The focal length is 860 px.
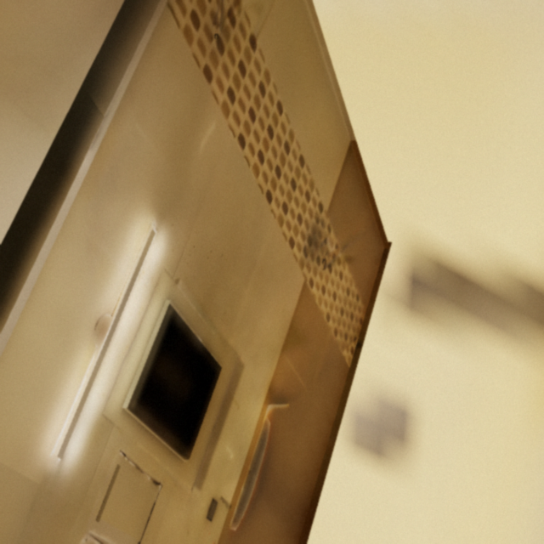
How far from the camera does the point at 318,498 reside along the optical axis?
3.677 meters

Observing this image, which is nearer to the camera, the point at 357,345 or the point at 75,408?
the point at 75,408

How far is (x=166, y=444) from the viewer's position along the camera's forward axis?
2.369 metres

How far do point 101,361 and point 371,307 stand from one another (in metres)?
2.219

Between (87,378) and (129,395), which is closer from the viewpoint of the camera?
(87,378)

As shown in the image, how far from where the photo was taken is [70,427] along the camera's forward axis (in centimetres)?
193.9

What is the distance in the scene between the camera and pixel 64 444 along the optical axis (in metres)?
1.927

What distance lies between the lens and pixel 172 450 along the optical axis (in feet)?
7.921

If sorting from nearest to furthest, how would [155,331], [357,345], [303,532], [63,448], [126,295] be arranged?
[63,448] → [126,295] → [155,331] → [303,532] → [357,345]

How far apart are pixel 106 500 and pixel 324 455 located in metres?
1.767

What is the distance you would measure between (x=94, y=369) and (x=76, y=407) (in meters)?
0.098

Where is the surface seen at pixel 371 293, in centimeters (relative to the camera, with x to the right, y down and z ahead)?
(47.8, 10.4, 409.7)

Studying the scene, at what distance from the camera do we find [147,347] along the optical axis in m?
2.215

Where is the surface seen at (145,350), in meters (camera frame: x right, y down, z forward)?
(-0.326, 0.203, 2.211)

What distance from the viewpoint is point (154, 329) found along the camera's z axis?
7.339 ft

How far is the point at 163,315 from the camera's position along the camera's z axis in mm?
2250
